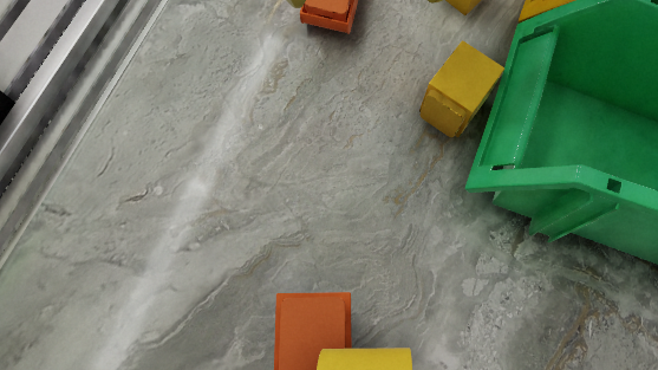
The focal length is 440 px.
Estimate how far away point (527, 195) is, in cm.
25.0
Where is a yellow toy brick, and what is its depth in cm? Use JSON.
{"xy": [440, 102], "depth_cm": 26.0}
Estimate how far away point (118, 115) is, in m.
0.268
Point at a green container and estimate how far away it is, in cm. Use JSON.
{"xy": [636, 85], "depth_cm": 28.0}
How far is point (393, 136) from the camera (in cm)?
28.4
